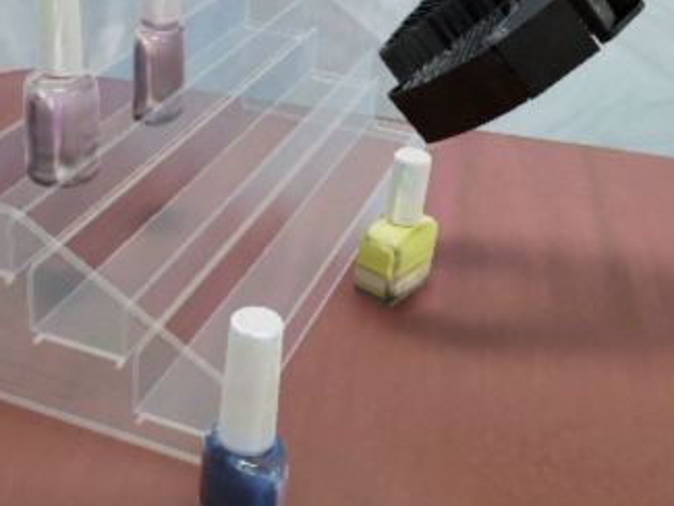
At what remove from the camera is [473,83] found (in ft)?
1.240

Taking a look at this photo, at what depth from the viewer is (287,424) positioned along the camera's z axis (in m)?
0.377

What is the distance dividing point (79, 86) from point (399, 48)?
0.446 feet

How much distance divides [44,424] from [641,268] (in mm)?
306

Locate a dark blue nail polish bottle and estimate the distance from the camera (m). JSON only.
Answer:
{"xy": [239, 486], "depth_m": 0.295}

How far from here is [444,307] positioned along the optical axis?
0.462m

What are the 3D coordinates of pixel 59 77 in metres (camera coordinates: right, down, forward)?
(-0.107, -0.067, 0.382)

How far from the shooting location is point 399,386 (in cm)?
40.6

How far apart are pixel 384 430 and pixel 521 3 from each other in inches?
6.45

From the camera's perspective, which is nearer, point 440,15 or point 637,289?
point 440,15

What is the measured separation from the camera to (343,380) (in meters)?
0.405

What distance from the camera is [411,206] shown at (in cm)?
44.2

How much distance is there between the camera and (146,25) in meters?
0.444

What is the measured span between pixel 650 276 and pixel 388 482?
21.4 centimetres

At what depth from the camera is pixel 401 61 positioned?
437 mm

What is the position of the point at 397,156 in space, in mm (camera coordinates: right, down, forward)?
(25, -41, 436)
